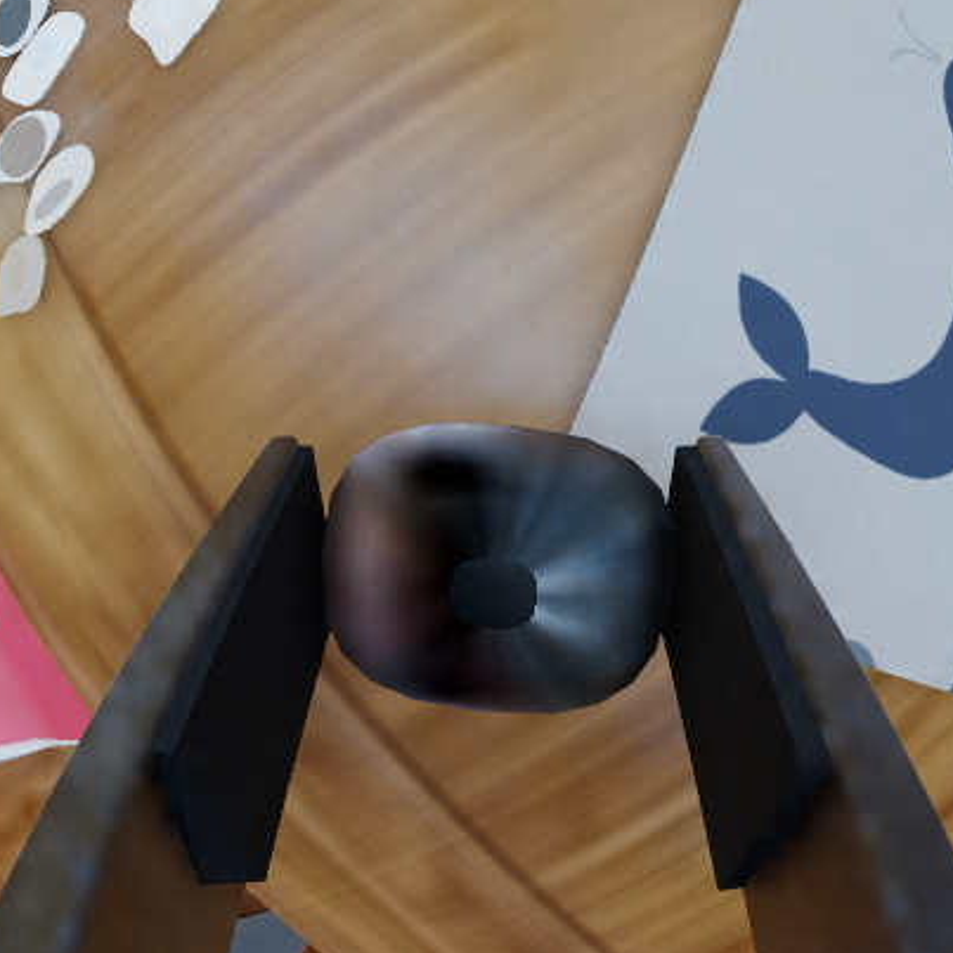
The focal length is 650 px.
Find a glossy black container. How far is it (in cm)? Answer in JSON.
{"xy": [485, 604], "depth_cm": 8.0}
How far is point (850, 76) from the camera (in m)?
0.148
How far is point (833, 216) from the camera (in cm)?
15.0
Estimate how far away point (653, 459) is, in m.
0.153
